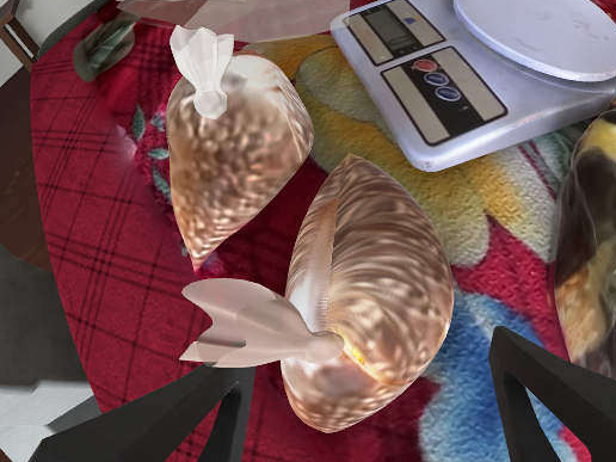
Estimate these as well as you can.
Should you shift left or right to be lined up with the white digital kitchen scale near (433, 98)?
right
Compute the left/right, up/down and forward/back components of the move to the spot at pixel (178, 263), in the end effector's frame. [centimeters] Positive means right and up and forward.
[-11.0, -1.6, 8.0]
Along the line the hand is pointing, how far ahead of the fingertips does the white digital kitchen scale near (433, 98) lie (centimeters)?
12.9
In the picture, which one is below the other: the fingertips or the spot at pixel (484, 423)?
the spot at pixel (484, 423)
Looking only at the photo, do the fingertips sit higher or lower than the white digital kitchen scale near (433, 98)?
lower
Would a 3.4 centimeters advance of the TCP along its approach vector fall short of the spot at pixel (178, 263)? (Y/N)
Y
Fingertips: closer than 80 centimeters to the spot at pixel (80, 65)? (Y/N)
Y
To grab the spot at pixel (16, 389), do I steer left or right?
left
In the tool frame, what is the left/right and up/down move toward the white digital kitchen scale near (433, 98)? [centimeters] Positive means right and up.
[4.0, 7.1]
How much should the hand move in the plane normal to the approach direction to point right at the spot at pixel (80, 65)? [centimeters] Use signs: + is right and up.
[-28.0, 12.2]
